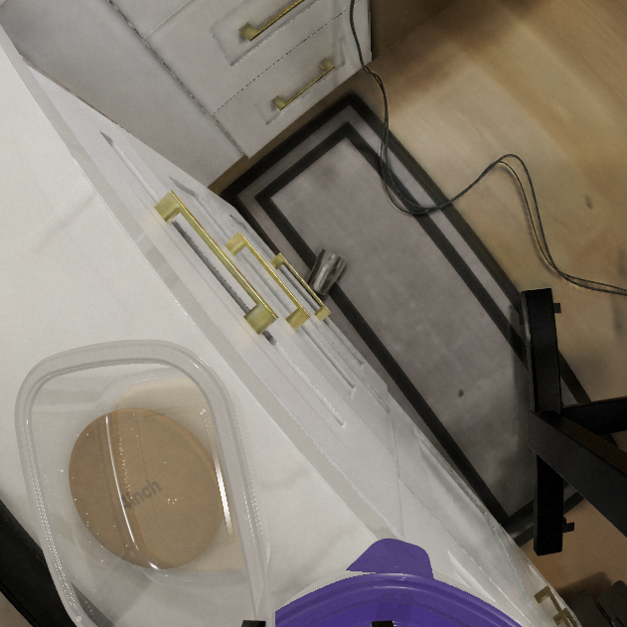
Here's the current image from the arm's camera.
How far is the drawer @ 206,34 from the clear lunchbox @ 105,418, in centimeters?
approximately 58.4 cm
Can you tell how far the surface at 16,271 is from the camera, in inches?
approximately 10.9 in
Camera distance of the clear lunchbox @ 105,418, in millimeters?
approximately 252 mm
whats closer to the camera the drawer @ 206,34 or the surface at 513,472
the drawer @ 206,34
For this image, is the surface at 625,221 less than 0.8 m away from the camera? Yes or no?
no
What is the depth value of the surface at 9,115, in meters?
approximately 0.280 m
